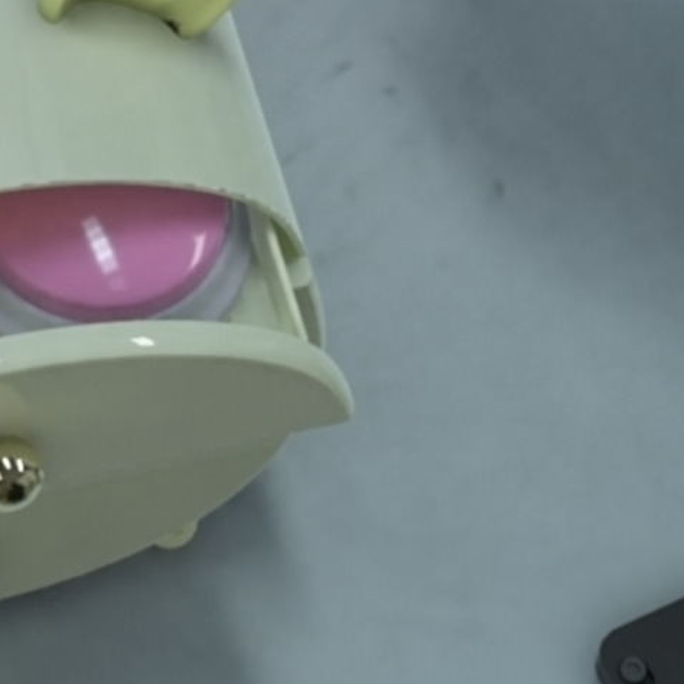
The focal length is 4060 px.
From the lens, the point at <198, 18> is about 112 cm away.
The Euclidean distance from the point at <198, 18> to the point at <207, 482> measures 18 cm.
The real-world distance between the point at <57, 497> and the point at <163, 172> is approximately 16 cm.
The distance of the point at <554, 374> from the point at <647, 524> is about 6 cm.
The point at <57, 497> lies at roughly 122 cm from the camera.
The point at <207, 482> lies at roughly 124 cm from the camera.
